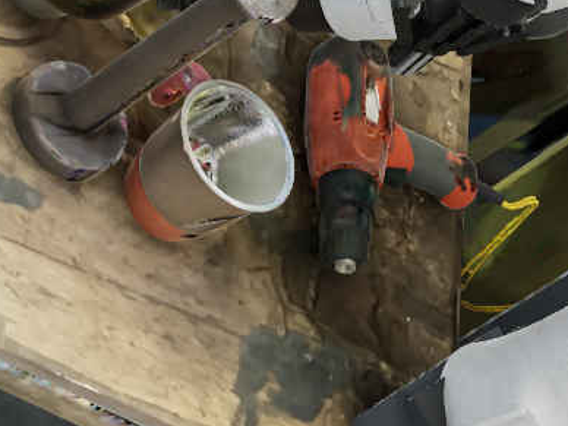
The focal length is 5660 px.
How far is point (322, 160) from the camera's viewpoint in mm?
4602

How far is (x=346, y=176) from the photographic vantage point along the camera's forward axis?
459.2cm

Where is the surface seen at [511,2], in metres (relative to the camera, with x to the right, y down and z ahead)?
(0.169, -0.157, 4.208)

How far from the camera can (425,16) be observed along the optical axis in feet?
14.08

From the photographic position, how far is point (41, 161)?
444.1cm

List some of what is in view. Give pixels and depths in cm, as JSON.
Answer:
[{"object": "grey-brown flanged cylinder", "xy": [54, 132], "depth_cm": 443.7}, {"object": "tapered round container", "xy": [256, 155], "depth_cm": 449.8}]

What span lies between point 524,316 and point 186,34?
0.74 meters

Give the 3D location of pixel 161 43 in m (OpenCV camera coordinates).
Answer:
(-0.094, -0.131, 4.364)

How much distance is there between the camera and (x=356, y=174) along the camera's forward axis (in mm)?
4593

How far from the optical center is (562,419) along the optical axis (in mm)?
4426

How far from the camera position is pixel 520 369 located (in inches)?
174.96

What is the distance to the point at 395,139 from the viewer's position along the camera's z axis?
183.20 inches
